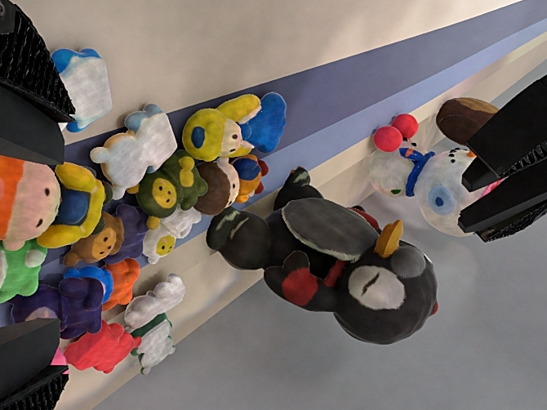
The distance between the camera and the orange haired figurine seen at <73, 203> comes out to 10.3 inches.
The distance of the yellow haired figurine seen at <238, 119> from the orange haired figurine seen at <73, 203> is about 5.8 inches.
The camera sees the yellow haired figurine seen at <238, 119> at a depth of 14.6 inches.
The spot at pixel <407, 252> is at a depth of 15.8 inches.
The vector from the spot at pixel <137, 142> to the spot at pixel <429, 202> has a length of 16.7 inches.
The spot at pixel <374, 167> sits 26.8 inches from the camera.
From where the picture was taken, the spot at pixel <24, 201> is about 9.4 inches away.
